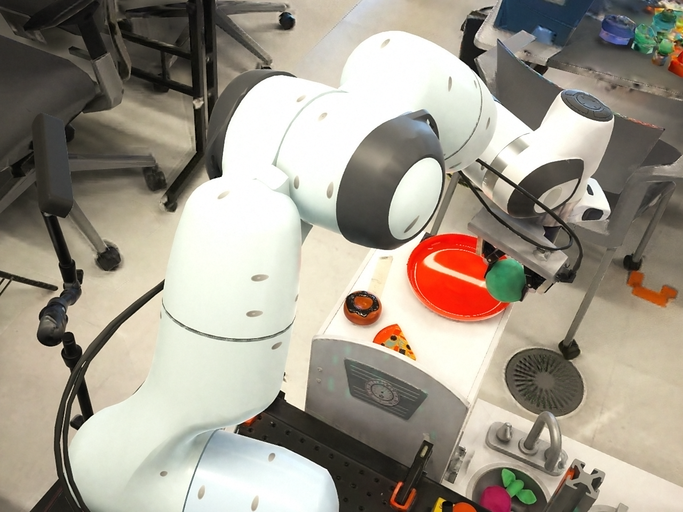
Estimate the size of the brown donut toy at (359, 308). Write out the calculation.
True span ≈ 6.0 cm
Edge pixels: (343, 308), (381, 308)
Apparent span = 381 - 343 = 38 px
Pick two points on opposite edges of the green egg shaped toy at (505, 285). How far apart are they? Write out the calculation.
True span ≈ 6.6 cm
Edge pixels: (505, 259), (505, 302)
Apparent span = 302 - 259 = 43 px
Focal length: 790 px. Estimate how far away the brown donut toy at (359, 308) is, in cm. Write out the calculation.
Depth = focal length * true span / apparent span = 790 * 6.0 / 38 = 124.7 cm
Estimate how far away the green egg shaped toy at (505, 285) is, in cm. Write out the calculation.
Depth = focal length * true span / apparent span = 790 * 6.6 / 43 = 121.3 cm
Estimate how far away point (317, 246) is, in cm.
247.7
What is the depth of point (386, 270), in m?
1.322
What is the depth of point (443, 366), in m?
1.199
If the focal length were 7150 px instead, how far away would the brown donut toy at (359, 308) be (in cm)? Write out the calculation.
Depth = focal length * true span / apparent span = 7150 * 6.0 / 38 = 1128.9 cm
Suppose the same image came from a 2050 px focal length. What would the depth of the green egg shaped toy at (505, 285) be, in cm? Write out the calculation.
Depth = focal length * true span / apparent span = 2050 * 6.6 / 43 = 314.7 cm
